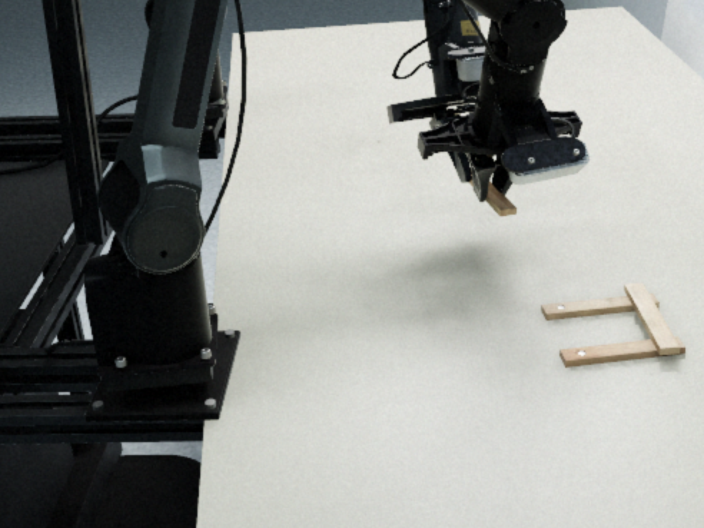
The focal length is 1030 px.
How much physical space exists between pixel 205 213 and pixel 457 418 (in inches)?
82.72

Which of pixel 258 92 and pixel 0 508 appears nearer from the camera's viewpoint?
pixel 0 508

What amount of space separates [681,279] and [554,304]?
14.2 centimetres

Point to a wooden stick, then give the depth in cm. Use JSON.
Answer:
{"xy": [616, 351], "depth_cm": 89.3}

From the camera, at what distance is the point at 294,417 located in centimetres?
85.1

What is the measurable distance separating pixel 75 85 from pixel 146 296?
354 mm

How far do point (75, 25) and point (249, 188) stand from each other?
0.973 ft

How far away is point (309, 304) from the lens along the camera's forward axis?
100.3cm

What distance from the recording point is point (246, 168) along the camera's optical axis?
1.290 meters

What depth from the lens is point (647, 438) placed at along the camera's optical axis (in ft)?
2.631

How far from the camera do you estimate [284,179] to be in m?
1.255

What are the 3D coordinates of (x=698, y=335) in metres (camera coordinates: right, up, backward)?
(0.314, -0.065, -0.919)

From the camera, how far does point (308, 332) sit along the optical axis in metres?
0.959

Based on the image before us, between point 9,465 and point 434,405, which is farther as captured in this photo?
point 9,465

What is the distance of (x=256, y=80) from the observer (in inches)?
61.87

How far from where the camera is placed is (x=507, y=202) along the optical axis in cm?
102.1

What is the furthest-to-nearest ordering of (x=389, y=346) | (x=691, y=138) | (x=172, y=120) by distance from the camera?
(x=691, y=138) → (x=389, y=346) → (x=172, y=120)

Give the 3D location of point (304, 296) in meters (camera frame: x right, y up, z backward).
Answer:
(-0.047, -0.032, -1.015)
